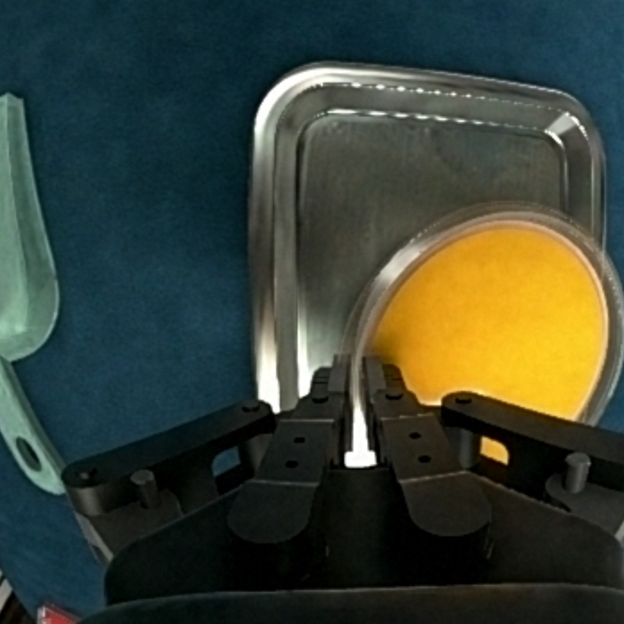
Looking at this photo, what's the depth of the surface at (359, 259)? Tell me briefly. I'd estimate 18.6 centimeters.
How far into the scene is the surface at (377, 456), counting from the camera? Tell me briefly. 11.4 centimeters.
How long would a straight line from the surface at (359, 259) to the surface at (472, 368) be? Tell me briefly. They're about 7.1 centimeters apart.
